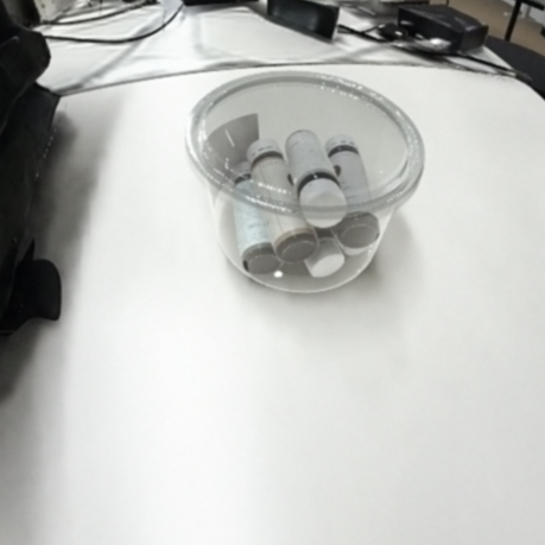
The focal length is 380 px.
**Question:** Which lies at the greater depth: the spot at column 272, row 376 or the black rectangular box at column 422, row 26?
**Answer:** The black rectangular box at column 422, row 26.

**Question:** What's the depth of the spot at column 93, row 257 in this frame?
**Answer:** About 22.7 cm.

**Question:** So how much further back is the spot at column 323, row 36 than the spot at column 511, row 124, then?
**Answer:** About 9.1 cm.

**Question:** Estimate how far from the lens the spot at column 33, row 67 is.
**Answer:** About 22.6 cm.

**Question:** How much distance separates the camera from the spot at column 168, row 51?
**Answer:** About 40.0 cm.

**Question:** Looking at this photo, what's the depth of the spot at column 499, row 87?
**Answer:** About 38.9 cm.

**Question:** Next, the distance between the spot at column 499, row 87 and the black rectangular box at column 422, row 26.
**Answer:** About 14.1 cm.

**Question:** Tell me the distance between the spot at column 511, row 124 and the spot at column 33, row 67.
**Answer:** About 46.3 cm.

